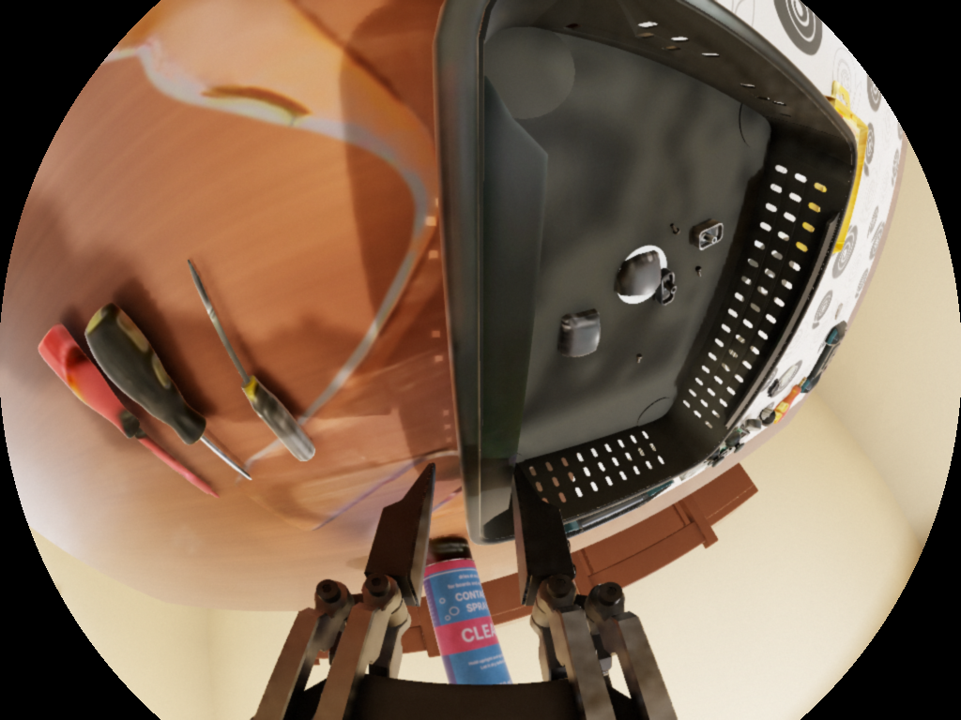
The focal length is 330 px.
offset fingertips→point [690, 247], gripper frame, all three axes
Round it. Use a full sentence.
In the end effector's own frame, reaching point [690, 247] takes a move of 11 centimetres to the right, 9 centimetres up and 4 centimetres forward.

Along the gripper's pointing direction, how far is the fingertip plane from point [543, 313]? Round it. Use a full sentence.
Ignoring sideways offset, point [543, 313] is ahead of the fingertips along the gripper's pointing direction by 3 centimetres.

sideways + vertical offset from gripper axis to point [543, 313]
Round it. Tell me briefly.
Move 3 centimetres to the right and 6 centimetres up.

